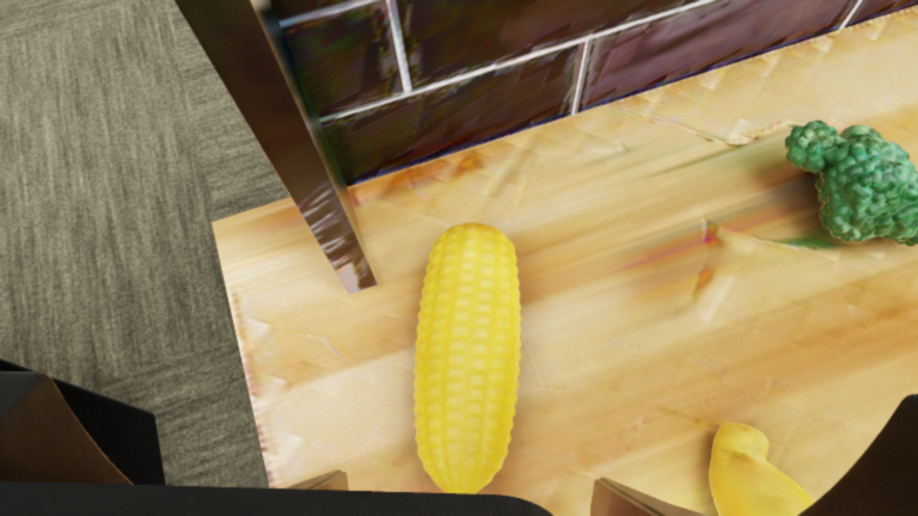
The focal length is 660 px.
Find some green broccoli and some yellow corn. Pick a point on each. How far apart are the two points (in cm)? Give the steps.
Green broccoli: at (882, 184), depth ≈ 22.2 cm
Yellow corn: at (467, 435), depth ≈ 20.5 cm
Offset in the image plane ≈ 16.0 cm
Depth offset = 22.2 − 20.5 = 1.7 cm
Straight-line distance = √(offset in the image plane² + depth offset²) = √(16.0² + 1.7²) = 16.1 cm
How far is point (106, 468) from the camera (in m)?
0.06
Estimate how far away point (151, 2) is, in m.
1.06
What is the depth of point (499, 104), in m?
0.26
